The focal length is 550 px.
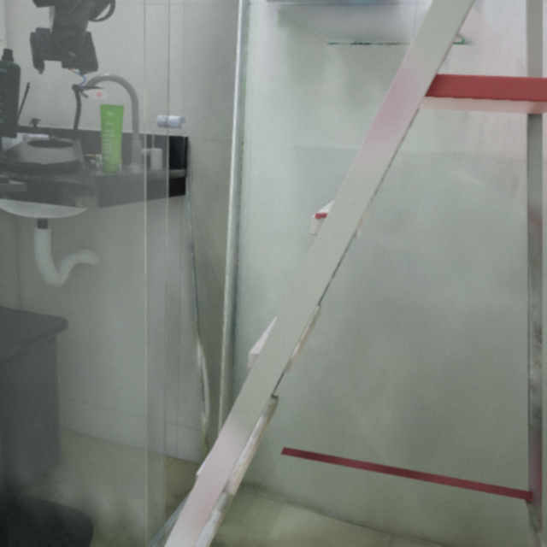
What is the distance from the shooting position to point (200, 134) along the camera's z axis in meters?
1.482

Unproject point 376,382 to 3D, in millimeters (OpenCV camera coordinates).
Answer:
(276, 292, 1467)

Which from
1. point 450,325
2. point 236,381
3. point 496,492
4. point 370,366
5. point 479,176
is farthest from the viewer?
point 236,381

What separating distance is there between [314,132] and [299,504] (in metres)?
1.070

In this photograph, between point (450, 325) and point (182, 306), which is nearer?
point (450, 325)

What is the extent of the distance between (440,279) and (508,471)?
52.2cm

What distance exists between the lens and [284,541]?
1.479 m

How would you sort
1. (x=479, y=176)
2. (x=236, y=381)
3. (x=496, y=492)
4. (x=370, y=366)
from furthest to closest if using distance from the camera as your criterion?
(x=236, y=381)
(x=370, y=366)
(x=479, y=176)
(x=496, y=492)

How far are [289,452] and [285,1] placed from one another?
3.552 ft

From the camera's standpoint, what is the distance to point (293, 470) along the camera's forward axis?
63.25 inches

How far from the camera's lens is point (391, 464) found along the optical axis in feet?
4.922

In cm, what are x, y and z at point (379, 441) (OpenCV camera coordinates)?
(29.1, 45.9, 149.8)

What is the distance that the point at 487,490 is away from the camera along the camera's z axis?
1.152 meters

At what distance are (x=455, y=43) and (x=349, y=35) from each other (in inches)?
9.66

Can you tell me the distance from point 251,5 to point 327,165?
0.440 metres

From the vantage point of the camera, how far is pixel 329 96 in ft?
4.439

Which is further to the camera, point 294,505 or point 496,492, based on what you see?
point 294,505

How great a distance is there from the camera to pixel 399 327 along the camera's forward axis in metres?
1.415

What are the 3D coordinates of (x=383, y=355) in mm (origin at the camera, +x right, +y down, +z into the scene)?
(290, 215, 1445)

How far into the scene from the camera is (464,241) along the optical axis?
4.320ft

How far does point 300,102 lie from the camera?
1379 mm

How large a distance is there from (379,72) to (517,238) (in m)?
0.510
